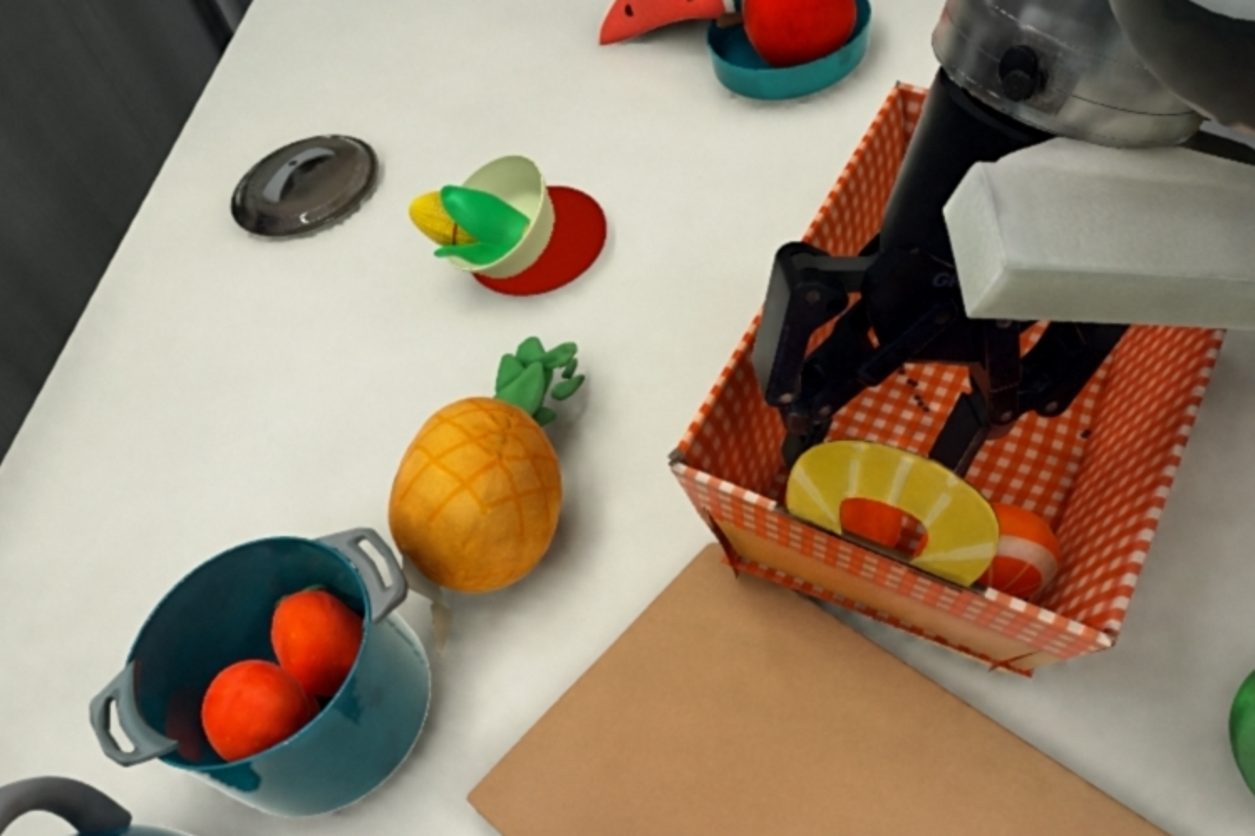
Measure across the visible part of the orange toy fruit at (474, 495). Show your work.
Physical span ≈ 8.2 cm
Edges: (394, 480), (559, 511)
Span in the image = √((559 − 394)² + (511 − 480)²) = 168 px
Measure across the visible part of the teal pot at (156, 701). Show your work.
Physical span ≈ 14.7 cm
Edges: (92, 726), (422, 643)
Span in the image = √((422 − 92)² + (726 − 643)²) = 340 px
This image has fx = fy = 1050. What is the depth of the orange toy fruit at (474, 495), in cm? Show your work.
Depth = focal length × physical span ÷ span in the image = 1050 × 8.2 ÷ 168 = 51.2 cm
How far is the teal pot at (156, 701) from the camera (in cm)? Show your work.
Depth = focal length × physical span ÷ span in the image = 1050 × 14.7 ÷ 340 = 45.4 cm
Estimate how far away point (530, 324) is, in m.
0.662
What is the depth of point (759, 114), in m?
0.731
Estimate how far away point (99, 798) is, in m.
0.453
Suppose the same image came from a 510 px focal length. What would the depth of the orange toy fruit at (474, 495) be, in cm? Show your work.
Depth = focal length × physical span ÷ span in the image = 510 × 8.2 ÷ 168 = 24.9 cm
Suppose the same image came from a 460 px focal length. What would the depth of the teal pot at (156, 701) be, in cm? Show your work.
Depth = focal length × physical span ÷ span in the image = 460 × 14.7 ÷ 340 = 19.9 cm
